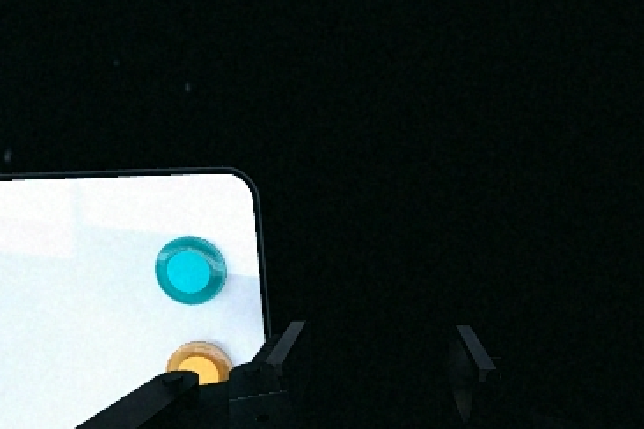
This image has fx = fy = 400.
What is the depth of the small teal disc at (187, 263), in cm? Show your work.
Real size ≈ 3.0 cm
Edges: (175, 239), (206, 302)
Apparent size = √((206 - 175)² + (302 - 239)²) = 70 px
Depth = focal length × real size / apparent size = 400 × 3.0 / 70 = 17.1 cm
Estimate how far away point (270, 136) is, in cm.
17.1
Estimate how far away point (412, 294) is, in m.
0.181
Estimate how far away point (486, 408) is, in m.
0.084
